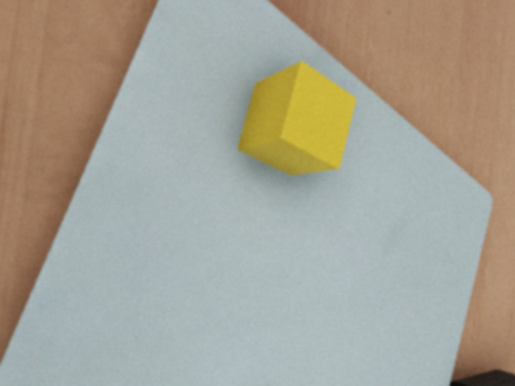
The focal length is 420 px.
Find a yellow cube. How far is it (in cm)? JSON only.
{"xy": [300, 100], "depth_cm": 12.1}
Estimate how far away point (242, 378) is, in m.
0.14
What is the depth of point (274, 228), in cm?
14.8
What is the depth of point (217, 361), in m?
0.14
